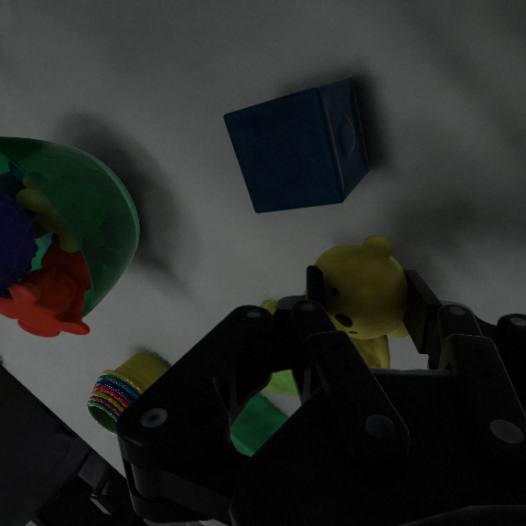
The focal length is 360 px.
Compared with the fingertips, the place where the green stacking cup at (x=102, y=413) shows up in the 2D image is lower.
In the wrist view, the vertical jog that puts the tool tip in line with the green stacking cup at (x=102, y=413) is 25.4cm down.
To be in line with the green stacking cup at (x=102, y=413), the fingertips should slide 26.2cm to the left.
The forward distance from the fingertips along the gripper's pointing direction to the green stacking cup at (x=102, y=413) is 17.0cm.
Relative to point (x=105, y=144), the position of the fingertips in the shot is lower.
